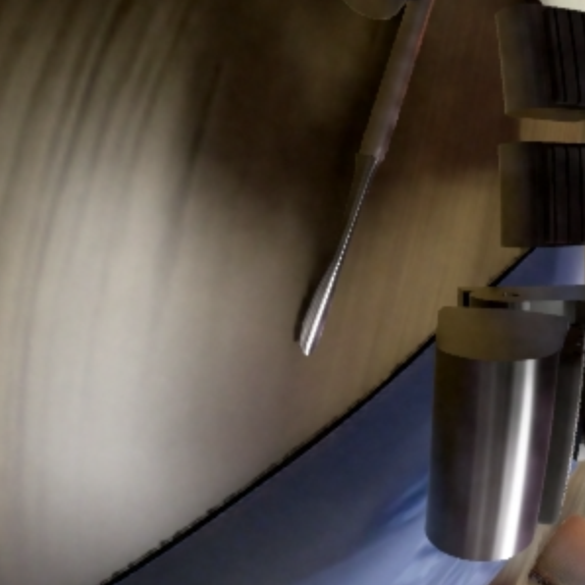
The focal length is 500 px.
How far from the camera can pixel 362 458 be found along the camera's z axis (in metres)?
0.121

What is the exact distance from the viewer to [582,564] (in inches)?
9.01

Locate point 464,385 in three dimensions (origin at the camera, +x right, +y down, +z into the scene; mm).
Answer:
(16, 9, 44)

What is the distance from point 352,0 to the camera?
3.12 inches

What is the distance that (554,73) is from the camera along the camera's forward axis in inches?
3.23

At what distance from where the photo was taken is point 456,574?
0.176 meters

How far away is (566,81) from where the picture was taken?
0.082m

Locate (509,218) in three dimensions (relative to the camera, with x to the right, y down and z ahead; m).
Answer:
(0.046, -0.015, 0.099)

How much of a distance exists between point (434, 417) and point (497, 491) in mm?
10

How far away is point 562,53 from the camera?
0.081 meters

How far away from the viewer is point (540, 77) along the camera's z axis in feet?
0.275

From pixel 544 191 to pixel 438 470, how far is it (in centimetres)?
7.1

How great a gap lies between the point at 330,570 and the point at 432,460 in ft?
0.295

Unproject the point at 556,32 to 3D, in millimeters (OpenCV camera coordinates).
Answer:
(52, -51, 81)

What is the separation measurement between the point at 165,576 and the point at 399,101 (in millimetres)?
120

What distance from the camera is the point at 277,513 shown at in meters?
0.114
